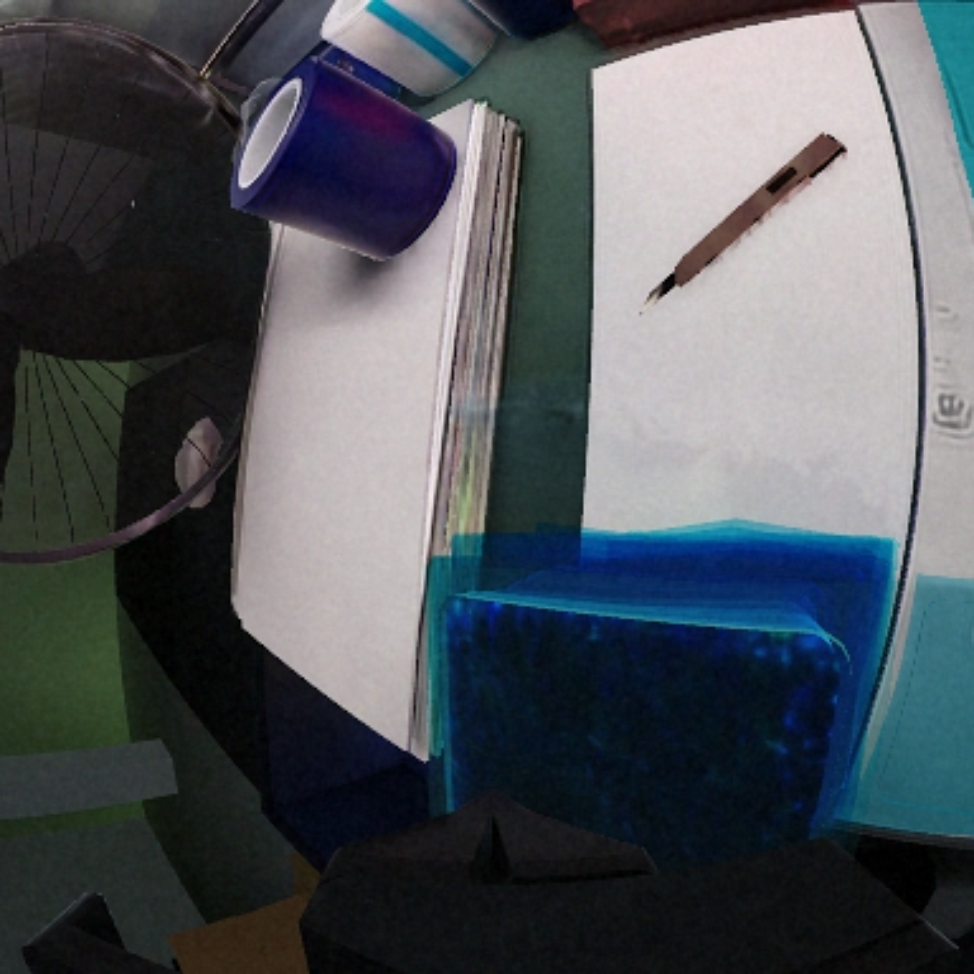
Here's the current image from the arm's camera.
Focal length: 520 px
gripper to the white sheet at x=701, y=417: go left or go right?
right
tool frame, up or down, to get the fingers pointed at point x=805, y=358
up
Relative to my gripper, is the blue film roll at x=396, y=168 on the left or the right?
left
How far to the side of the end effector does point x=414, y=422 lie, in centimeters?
left 5.4
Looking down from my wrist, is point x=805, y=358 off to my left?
No.
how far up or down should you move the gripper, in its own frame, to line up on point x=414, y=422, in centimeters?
up 14.6
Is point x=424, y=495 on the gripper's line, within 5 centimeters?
No.
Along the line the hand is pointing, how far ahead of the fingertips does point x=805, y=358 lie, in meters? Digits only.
0.092
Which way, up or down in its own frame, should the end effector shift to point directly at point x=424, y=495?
up
